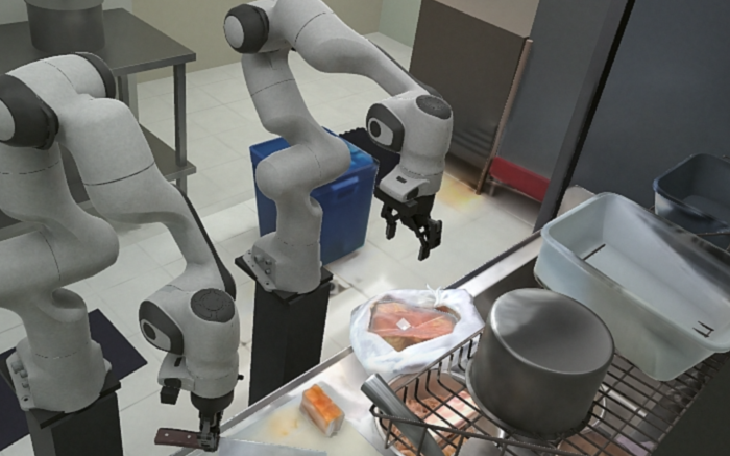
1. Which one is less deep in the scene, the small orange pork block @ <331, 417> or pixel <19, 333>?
the small orange pork block @ <331, 417>
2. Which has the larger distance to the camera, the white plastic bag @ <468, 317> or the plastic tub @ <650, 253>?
the white plastic bag
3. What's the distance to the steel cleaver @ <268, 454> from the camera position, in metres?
1.29 m
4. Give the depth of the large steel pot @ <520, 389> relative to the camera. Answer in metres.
0.93 m
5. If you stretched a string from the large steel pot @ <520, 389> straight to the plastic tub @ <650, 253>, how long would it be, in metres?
0.50 m
